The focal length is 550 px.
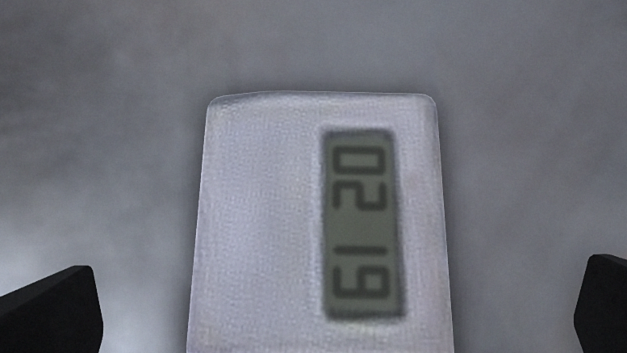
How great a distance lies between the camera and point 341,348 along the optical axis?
0.105 meters

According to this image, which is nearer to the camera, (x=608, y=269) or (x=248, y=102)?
(x=608, y=269)

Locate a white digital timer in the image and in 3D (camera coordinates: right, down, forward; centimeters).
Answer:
[339, 183], at (0.5, 0.2, 11.5)

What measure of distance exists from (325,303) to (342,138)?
0.035m

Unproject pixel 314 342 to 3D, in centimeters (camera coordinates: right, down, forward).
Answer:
(0.0, 3.1, 10.5)

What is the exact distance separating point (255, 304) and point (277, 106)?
0.043 m

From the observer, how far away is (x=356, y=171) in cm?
11.6

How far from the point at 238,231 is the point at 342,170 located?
0.083 feet

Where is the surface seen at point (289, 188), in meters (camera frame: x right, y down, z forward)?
(-0.005, 0.003, 0.114)

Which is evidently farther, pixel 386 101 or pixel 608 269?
pixel 386 101

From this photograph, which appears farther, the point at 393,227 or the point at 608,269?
the point at 393,227

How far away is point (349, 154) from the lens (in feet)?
0.385

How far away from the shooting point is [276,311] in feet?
0.350

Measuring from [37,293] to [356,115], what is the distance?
2.85 inches

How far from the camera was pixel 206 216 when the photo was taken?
116 mm

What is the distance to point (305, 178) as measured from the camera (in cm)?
11.5

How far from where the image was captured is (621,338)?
0.260ft

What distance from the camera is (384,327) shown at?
106mm
